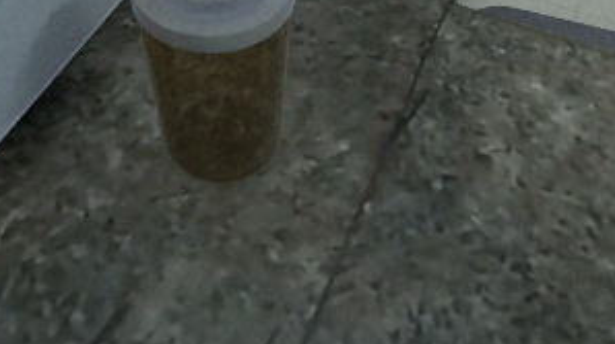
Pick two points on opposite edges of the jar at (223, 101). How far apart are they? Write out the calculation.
True size ≈ 6.0 cm
Edges: (157, 106), (284, 97)
Apparent size = √((284 - 157)² + (106 - 97)²) = 127 px
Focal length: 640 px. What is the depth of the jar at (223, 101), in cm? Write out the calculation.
Depth = focal length × true size / apparent size = 640 × 6.0 / 127 = 30.2 cm
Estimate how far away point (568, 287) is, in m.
0.306
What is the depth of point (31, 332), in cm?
29.8
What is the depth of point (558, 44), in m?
0.398
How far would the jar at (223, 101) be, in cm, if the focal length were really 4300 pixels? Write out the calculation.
Depth = focal length × true size / apparent size = 4300 × 6.0 / 127 = 203.1 cm
